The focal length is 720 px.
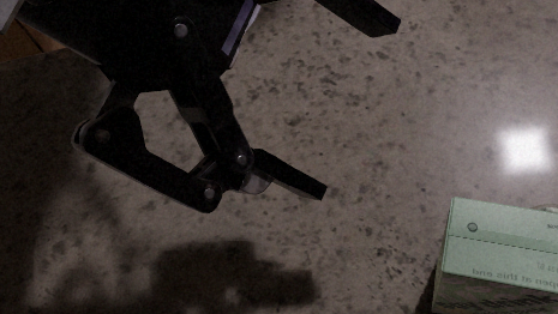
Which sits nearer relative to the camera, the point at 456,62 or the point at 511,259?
the point at 511,259

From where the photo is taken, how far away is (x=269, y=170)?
30.0 cm

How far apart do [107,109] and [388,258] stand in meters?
0.247

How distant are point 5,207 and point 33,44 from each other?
391mm

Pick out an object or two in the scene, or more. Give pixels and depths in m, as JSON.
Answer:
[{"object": "green box", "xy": [541, 241], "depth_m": 0.348}]

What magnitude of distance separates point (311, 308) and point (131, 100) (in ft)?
0.751

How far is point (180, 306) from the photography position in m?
0.471

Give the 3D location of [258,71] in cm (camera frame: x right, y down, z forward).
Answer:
(-1.5, -6.4, 53.2)

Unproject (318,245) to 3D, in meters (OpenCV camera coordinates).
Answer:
(0.026, 0.058, 0.474)

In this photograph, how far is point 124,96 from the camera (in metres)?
0.278

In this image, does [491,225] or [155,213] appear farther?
[155,213]

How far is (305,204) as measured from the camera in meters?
0.487

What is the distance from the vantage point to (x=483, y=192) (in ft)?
1.551

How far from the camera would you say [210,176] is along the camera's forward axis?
0.292 m

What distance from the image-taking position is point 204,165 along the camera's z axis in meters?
0.297

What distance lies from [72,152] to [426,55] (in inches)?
10.53

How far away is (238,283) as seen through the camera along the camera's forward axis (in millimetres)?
472
